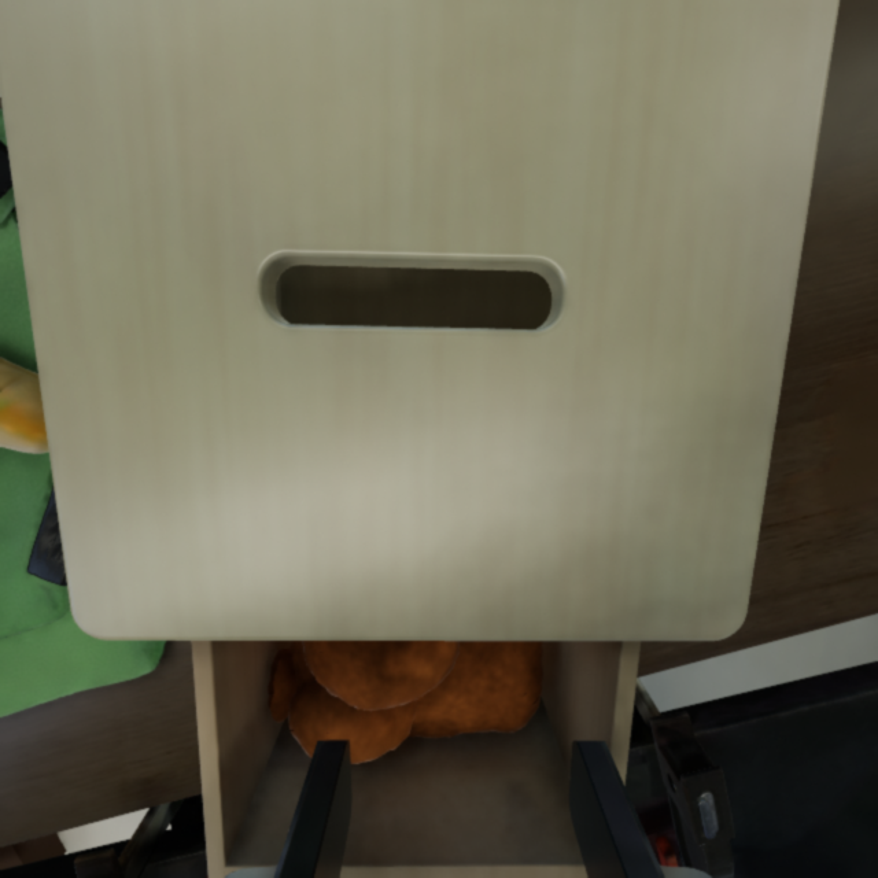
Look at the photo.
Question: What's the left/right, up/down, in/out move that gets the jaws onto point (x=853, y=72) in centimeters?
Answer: Right by 16.1 cm; up by 21.7 cm; forward by 10.2 cm.

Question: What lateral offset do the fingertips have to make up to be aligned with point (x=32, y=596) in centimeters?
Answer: Left by 18.9 cm.

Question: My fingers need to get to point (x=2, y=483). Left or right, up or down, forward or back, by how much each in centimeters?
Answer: Left by 19.4 cm; up by 5.0 cm; forward by 8.9 cm.

